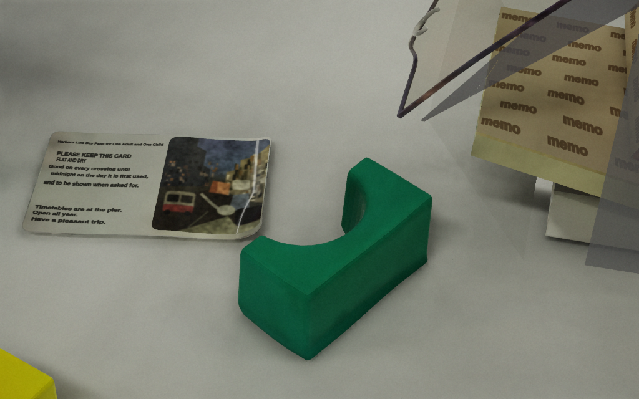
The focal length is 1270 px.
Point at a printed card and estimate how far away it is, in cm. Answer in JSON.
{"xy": [165, 176], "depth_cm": 45.6}
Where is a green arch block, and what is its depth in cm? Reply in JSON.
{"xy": [322, 275], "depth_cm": 38.3}
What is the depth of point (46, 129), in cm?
47.9
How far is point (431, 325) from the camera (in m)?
0.408
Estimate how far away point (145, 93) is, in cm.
49.6
